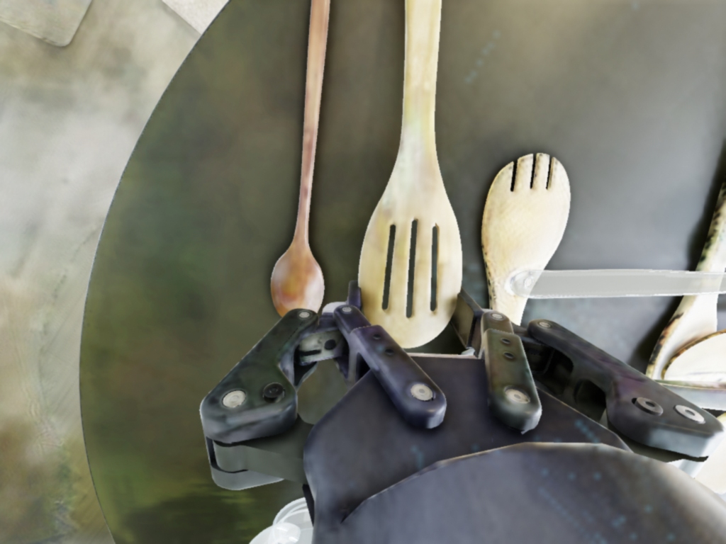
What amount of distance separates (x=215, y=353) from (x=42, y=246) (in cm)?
128.1

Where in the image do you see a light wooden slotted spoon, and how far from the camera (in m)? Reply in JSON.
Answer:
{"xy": [413, 173], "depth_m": 0.149}

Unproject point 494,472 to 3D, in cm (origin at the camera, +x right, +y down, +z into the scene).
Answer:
(1.7, 2.6, 3.5)

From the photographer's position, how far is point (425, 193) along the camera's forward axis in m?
0.148

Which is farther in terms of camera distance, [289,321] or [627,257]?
[627,257]

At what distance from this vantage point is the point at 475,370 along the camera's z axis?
90 millimetres

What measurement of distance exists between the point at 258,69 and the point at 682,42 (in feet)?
0.933

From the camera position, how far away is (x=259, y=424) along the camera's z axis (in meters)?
0.067

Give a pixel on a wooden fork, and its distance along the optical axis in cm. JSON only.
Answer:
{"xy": [507, 222], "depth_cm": 19.4}

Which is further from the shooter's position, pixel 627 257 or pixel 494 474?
pixel 627 257

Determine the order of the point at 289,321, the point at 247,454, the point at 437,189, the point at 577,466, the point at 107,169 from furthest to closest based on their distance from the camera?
the point at 107,169
the point at 437,189
the point at 289,321
the point at 247,454
the point at 577,466

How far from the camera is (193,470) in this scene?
254mm

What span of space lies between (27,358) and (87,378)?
4.597 feet

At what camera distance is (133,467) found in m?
0.253

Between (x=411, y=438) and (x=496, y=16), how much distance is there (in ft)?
0.810

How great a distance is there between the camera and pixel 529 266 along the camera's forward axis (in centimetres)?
20.3

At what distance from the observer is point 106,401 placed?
237 mm

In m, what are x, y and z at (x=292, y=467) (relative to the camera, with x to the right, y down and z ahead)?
(-0.018, 0.049, 0.067)

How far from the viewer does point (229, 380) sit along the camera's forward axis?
7.5 cm
